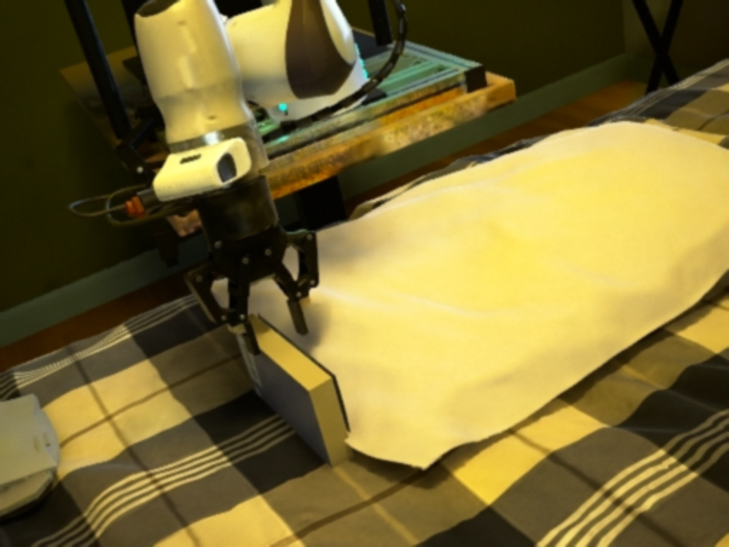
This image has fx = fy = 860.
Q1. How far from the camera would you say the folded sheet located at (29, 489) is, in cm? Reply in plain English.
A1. It's 87.9 cm away.

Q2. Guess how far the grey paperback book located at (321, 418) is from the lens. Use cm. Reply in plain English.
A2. I'd estimate 82.1 cm.

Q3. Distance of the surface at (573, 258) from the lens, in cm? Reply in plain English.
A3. I'd say 94.6 cm.

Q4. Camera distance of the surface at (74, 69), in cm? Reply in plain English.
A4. It's about 216.0 cm away.

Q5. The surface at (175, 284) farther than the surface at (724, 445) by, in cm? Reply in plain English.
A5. That's about 186.1 cm.

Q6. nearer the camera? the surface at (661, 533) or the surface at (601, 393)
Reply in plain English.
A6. Should be the surface at (661, 533).

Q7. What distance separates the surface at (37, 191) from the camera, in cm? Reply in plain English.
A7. About 241.4 cm.

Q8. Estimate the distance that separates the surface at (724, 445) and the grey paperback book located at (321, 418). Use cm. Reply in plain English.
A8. Somewhere around 36.6 cm.

